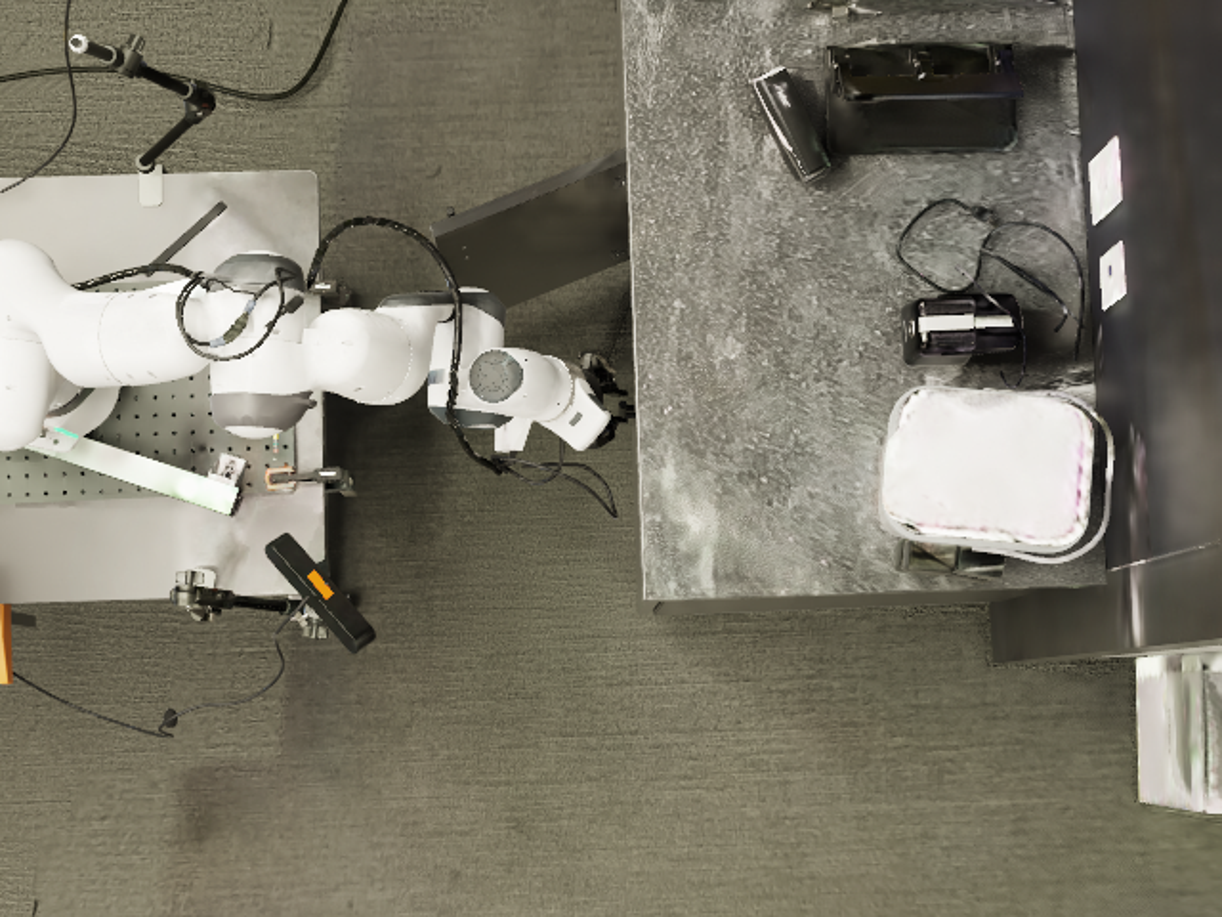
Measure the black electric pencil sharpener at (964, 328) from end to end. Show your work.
Actual size ≈ 15.6 cm
Opposite edges: (901, 332), (1017, 326)
Size in pixels = √((1017 − 901)² + (332 − 326)²) = 116 px
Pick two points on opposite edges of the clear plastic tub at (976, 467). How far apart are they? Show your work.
Actual size ≈ 20.1 cm
Opposite edges: (991, 551), (1000, 390)
Size in pixels = √((1000 − 991)² + (551 − 390)²) = 161 px
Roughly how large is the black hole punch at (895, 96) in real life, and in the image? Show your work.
Actual size ≈ 27.6 cm
Opposite edges: (824, 96), (1022, 96)
Size in pixels = 1022 − 824 = 198 px
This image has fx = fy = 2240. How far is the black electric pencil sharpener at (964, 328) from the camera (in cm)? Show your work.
Distance from the camera = focal length × actual size ÷ size in pixels = 2240 × 15.6 ÷ 116 = 301.2 cm
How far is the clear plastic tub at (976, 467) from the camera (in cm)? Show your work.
Distance from the camera = focal length × actual size ÷ size in pixels = 2240 × 20.1 ÷ 161 = 279.7 cm
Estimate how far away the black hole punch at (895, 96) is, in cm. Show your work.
Distance from the camera = focal length × actual size ÷ size in pixels = 2240 × 27.6 ÷ 198 = 312.2 cm
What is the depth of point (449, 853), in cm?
380.7
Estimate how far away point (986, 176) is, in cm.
306.6
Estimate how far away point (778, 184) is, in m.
3.061
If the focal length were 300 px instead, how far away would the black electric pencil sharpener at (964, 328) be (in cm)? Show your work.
Distance from the camera = focal length × actual size ÷ size in pixels = 300 × 15.6 ÷ 116 = 40.3 cm
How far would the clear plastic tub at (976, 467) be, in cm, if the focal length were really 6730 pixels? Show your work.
Distance from the camera = focal length × actual size ÷ size in pixels = 6730 × 20.1 ÷ 161 = 840.2 cm
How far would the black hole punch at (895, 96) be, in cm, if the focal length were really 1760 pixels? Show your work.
Distance from the camera = focal length × actual size ÷ size in pixels = 1760 × 27.6 ÷ 198 = 245.3 cm
